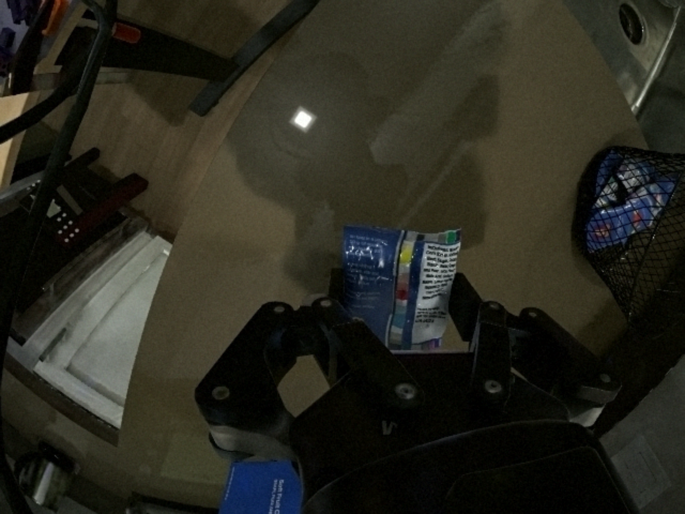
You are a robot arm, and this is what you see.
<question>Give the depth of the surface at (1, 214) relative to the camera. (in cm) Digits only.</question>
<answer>55.2</answer>
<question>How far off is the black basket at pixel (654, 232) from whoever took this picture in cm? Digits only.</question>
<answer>12.6</answer>
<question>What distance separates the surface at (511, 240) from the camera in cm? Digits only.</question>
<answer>25.0</answer>
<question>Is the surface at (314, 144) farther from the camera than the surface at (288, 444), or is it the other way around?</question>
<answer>surface at (314, 144)</answer>
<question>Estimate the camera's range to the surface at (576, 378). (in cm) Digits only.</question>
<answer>7.5</answer>
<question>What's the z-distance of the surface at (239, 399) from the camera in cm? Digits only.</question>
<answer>7.2</answer>
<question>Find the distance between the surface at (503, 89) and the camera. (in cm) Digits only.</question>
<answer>19.0</answer>
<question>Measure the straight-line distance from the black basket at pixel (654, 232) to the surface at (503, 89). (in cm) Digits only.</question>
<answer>15.3</answer>
